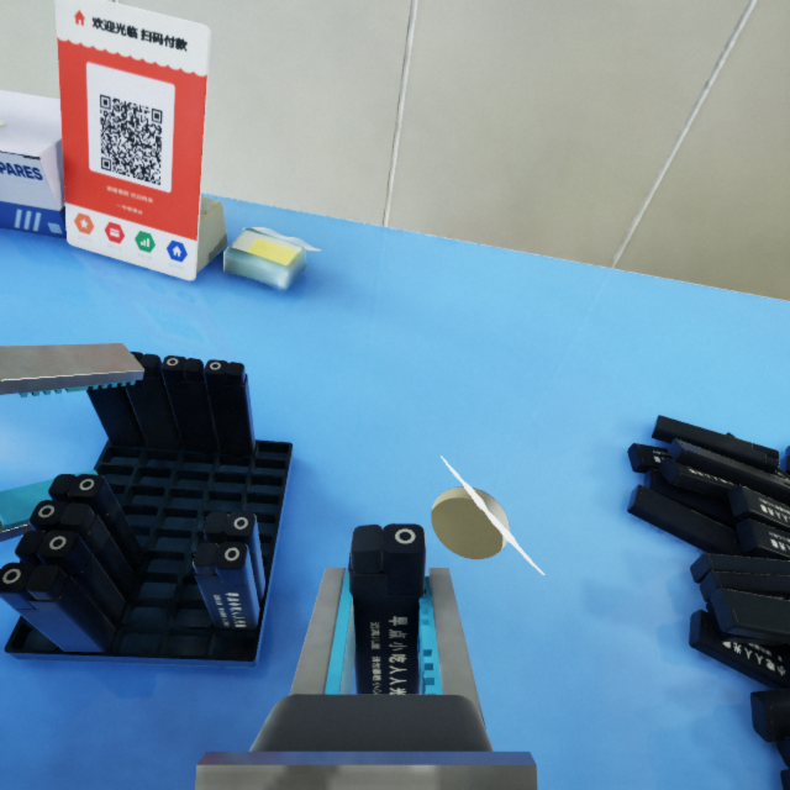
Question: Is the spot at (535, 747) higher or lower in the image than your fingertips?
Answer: lower

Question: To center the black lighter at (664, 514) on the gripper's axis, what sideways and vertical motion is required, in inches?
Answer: right by 6.8 inches / down by 2.2 inches

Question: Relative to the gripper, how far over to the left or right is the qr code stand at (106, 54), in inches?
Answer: left by 8.3 inches

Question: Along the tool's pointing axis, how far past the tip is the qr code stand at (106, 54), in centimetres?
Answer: roughly 28.9 centimetres

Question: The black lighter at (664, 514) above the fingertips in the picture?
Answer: yes

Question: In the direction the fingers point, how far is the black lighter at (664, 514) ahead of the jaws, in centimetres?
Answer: roughly 16.0 centimetres

